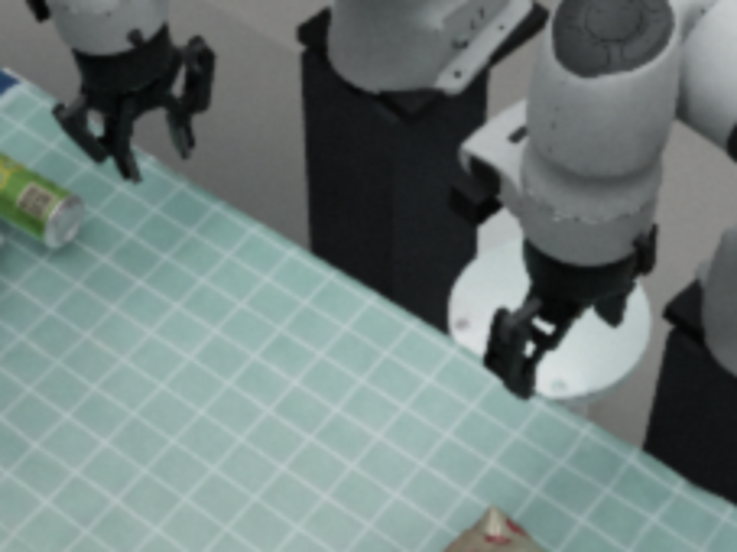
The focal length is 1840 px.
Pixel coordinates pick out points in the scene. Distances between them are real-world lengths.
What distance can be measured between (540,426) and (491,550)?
167 millimetres

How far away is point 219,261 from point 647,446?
0.47m

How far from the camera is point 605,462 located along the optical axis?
1.63 m

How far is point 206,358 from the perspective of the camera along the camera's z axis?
5.575ft

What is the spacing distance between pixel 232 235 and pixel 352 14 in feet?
0.83

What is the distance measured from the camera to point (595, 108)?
1066 millimetres

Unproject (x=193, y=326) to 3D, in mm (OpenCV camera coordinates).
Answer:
(-164, 47, 1721)

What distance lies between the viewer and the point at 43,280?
69.10 inches

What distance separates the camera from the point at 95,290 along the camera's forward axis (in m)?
1.75

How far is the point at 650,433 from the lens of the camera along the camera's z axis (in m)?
1.85

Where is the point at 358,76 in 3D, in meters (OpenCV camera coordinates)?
(-0.010, -0.202, 1.877)

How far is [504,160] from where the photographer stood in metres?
1.19

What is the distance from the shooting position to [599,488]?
5.295 feet

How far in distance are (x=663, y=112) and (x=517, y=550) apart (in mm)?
544

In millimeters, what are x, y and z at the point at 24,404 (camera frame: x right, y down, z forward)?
(-315, 117, 1670)

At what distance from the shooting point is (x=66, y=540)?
1.58 metres

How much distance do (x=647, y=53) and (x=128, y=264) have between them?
81.8 centimetres

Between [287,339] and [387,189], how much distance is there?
0.31 meters
